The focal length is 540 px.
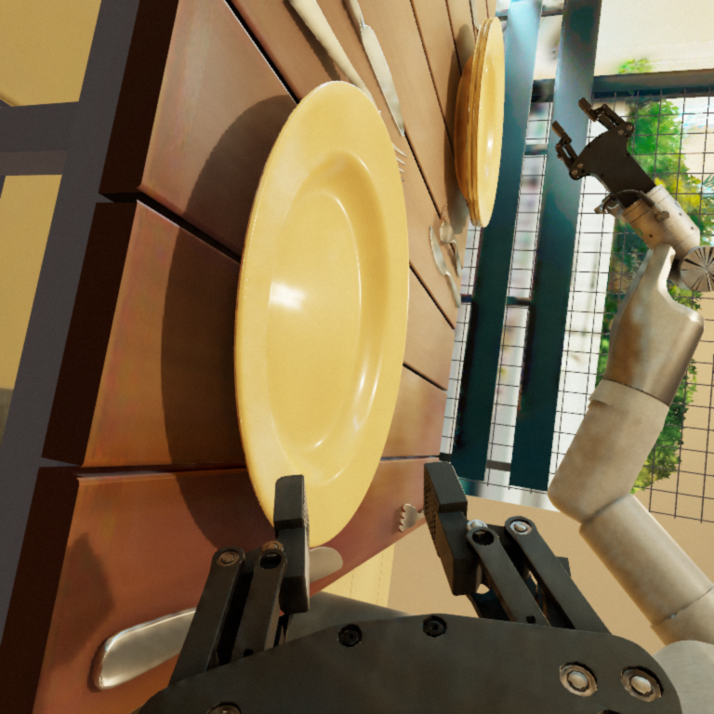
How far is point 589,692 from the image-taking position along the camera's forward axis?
3.58 inches

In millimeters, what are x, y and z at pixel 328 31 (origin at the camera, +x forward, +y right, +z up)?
(260, -14, 157)

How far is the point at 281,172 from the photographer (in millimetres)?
197

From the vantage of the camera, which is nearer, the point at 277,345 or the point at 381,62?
the point at 277,345

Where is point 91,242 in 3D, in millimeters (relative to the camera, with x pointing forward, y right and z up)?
(170, -84, 36)

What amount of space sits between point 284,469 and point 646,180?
0.67m

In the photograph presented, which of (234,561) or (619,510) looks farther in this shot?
(619,510)

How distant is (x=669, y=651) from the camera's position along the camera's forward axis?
475 mm

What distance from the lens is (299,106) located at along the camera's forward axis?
0.664 feet

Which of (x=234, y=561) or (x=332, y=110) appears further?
(x=332, y=110)

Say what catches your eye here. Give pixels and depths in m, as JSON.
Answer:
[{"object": "silver knife", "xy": [164, 645], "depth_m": 0.188}, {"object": "silver fork", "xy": [314, 19], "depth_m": 0.247}, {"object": "yellow plate", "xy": [460, 170], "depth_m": 0.605}]

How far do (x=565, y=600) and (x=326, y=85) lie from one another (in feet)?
0.67

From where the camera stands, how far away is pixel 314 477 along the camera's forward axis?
0.27 m

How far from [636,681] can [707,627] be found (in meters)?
0.62

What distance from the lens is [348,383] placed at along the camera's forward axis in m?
0.34

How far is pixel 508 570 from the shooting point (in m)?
0.12

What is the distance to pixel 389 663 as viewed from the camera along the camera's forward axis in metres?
0.10

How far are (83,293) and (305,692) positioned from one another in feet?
0.43
